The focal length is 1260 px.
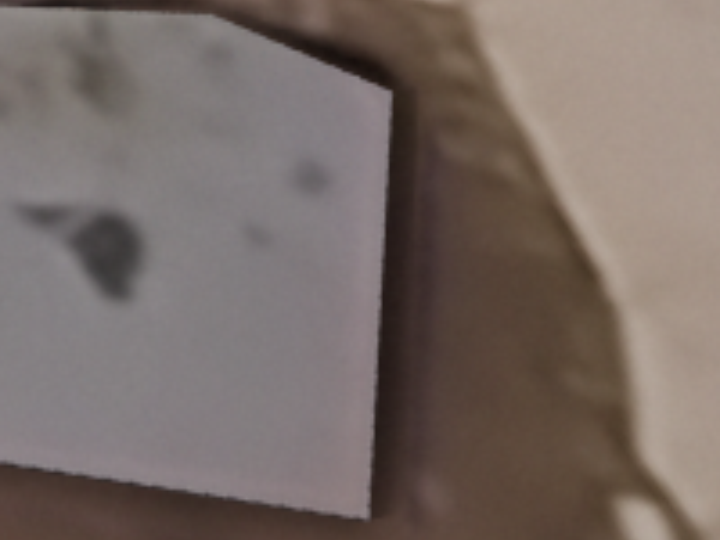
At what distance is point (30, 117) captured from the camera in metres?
0.373

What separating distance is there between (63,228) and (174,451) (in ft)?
0.240

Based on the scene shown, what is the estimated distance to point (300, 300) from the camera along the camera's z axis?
37.6 cm

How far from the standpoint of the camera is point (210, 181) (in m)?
0.379

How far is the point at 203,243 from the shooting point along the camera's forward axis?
1.227ft

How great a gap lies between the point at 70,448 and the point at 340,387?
0.080 m

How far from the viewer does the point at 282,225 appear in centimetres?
38.0

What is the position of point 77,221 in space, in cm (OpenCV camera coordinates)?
(-8.3, -1.4, 36.8)

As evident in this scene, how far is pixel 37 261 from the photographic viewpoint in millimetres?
362

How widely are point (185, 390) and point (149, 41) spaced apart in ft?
0.361

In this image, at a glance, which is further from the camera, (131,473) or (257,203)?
(257,203)

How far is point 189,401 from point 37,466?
0.153 ft

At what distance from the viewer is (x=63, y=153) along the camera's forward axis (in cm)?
37.2

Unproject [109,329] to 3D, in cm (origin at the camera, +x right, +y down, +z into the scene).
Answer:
(-7.2, 1.8, 36.2)

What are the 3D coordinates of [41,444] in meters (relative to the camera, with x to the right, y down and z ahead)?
(-0.089, 0.050, 0.350)

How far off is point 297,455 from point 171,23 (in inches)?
5.46

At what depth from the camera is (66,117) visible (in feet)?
1.231

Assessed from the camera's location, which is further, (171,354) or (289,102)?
(289,102)

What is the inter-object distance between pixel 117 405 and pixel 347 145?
0.349ft

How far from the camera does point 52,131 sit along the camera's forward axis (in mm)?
373
